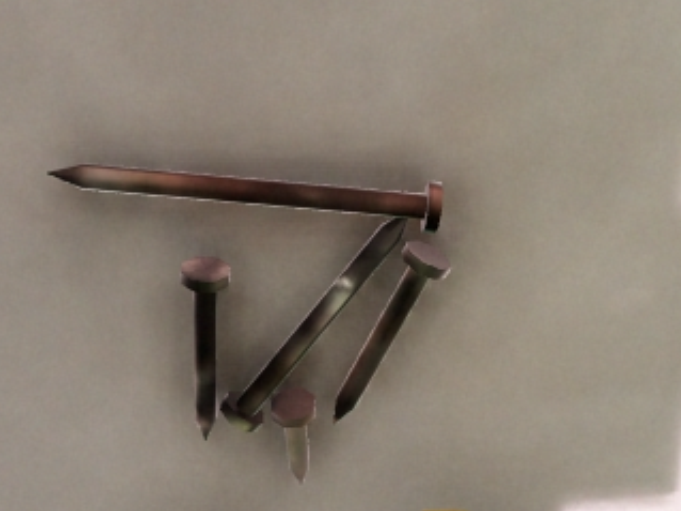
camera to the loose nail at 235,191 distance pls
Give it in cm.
9.1

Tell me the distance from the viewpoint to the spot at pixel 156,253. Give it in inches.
3.9

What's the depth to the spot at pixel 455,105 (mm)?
92

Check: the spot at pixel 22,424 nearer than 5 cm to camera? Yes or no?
no

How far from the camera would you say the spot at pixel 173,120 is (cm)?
9.2

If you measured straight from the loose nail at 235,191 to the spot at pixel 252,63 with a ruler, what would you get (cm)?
1.4

